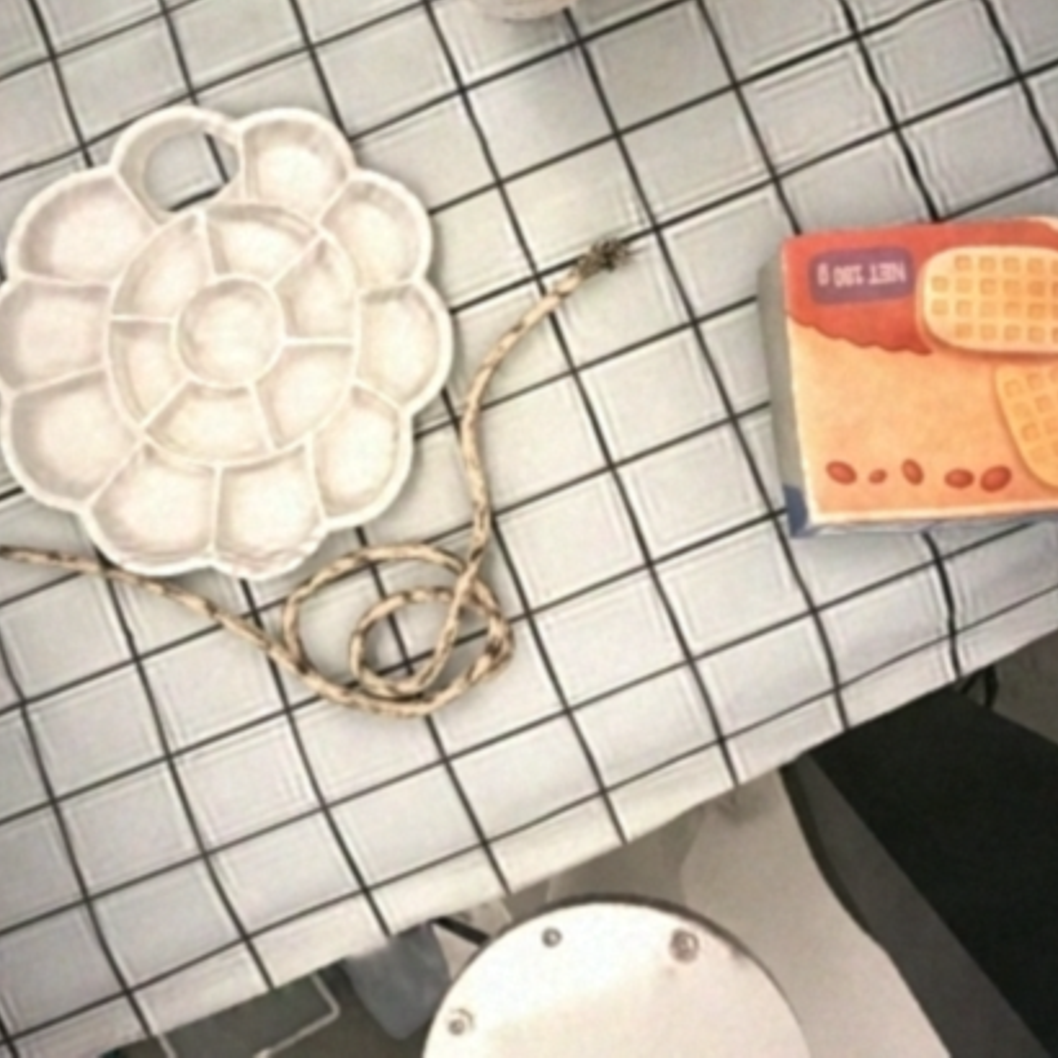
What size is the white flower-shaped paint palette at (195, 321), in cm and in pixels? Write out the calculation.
Real size ≈ 18.0 cm
Opposite edges: (43, 188), (397, 496)
Size in the image = √((397 - 43)² + (496 - 188)²) = 469 px
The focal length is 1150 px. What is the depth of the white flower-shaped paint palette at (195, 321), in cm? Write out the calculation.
Depth = focal length × real size / size in the image = 1150 × 18.0 / 469 = 44.1 cm
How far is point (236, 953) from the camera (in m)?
0.436
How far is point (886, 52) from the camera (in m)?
0.431
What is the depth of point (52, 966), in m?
0.431
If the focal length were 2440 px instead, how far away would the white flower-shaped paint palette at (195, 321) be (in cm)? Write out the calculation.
Depth = focal length × real size / size in the image = 2440 × 18.0 / 469 = 93.6 cm
